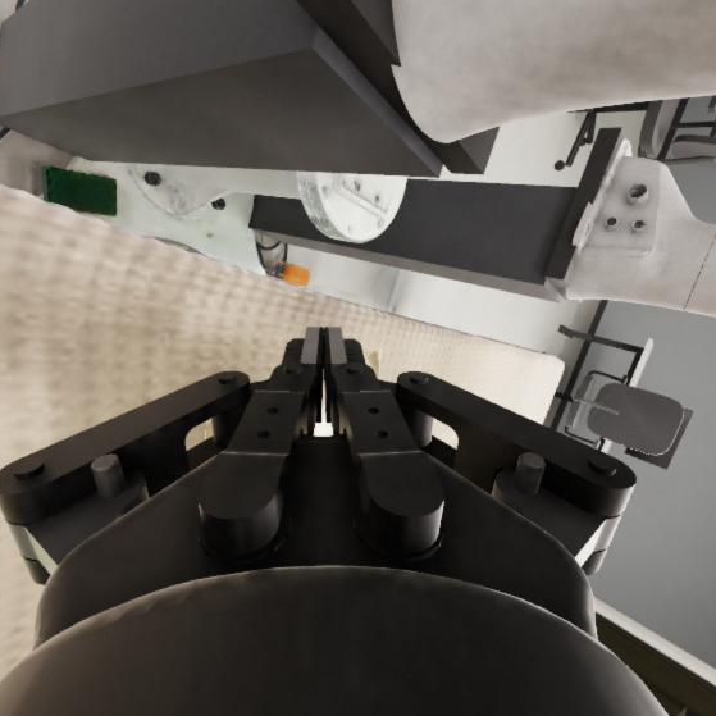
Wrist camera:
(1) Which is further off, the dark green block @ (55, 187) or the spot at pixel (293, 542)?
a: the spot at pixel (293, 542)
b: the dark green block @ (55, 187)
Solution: b
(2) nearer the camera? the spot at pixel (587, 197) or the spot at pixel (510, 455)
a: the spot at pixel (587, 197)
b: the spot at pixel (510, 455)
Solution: b
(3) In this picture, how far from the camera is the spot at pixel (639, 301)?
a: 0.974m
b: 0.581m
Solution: b
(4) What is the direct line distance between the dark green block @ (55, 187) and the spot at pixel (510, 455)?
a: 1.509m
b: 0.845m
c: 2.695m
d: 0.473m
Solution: b
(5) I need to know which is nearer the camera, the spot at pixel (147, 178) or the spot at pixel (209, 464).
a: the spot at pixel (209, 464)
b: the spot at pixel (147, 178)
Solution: a
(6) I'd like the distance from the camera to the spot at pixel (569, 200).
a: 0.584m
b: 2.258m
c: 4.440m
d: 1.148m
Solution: a
